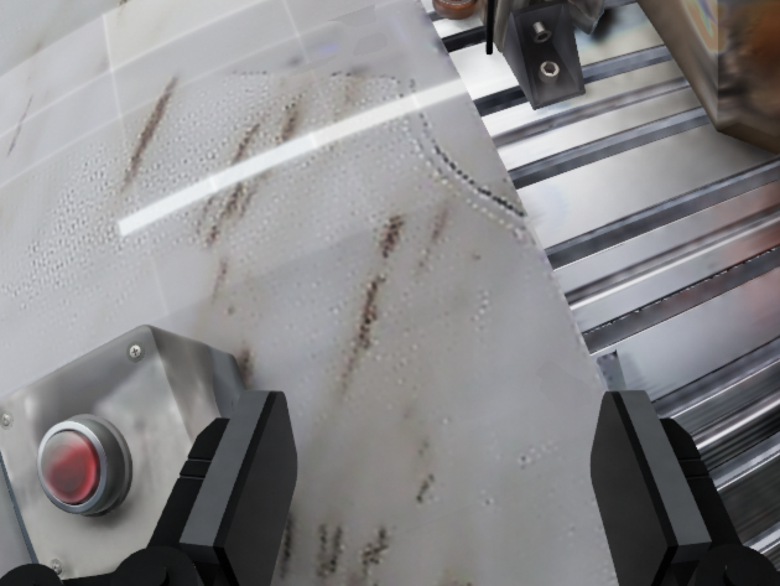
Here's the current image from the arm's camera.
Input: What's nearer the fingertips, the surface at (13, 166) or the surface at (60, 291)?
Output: The surface at (60, 291)
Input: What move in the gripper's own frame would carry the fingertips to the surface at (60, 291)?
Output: 19.0 cm left; 4.4 cm down; 14.5 cm forward
